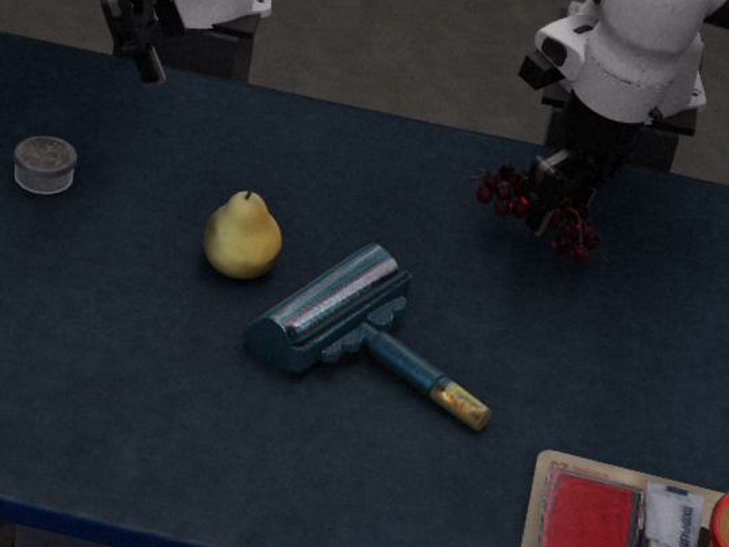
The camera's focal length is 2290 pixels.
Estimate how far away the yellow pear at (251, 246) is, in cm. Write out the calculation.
Physical span ≈ 7.5 cm
Endpoints: (216, 211), (271, 266)
Span in the image = sqrt((271 - 216)^2 + (266 - 211)^2) = 78 px
Distance = focal length * physical span / span in the image = 2290 * 7.5 / 78 = 220.2 cm
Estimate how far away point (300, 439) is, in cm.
203.6
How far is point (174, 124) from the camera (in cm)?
241.4
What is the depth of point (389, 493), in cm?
199.3
